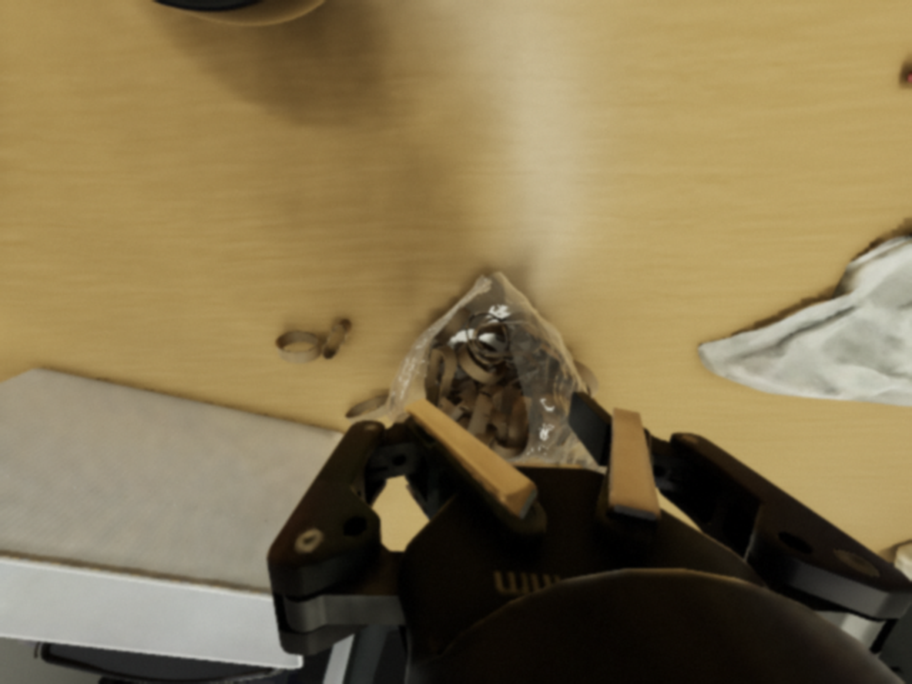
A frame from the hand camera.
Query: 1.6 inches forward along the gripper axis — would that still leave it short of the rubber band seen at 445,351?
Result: Yes
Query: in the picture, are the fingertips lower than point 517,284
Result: Yes
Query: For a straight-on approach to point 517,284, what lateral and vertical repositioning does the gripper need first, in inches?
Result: Right: 0.9 inches, up: 2.5 inches
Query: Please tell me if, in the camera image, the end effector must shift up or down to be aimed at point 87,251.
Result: Up
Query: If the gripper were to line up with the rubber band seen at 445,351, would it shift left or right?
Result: Left
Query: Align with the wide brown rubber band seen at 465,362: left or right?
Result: Left
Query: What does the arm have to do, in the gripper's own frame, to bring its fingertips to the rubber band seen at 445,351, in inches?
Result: Left: 1.5 inches, up: 0.5 inches, forward: 2.3 inches
